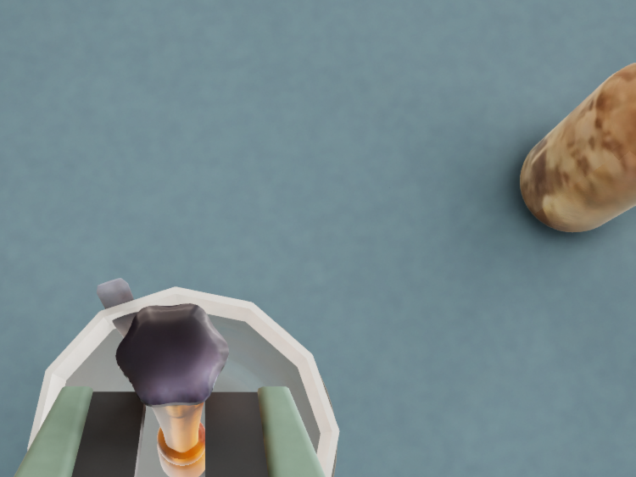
How far does the hand have to reach forward to get level with the metal spudger located at (106, 294)? (Unit: m) 0.053 m
Before approaching the metal spudger located at (106, 294), how far must I move horizontally and vertically to be lined up? (Unit: m) left by 0.015 m / up by 0.007 m
